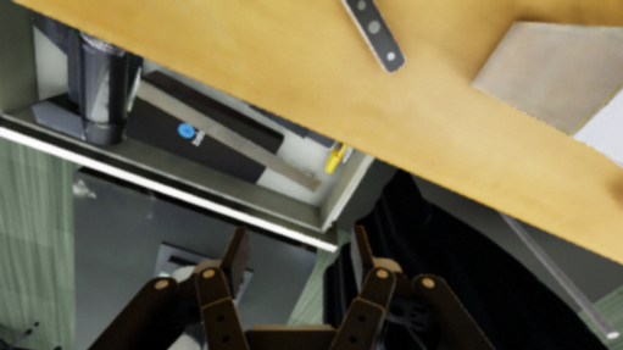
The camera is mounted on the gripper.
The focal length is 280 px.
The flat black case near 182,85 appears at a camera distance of 402mm.
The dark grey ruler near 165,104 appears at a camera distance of 389mm.
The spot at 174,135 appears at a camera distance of 417mm.
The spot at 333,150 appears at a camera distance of 451mm.
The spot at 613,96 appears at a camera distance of 134mm.
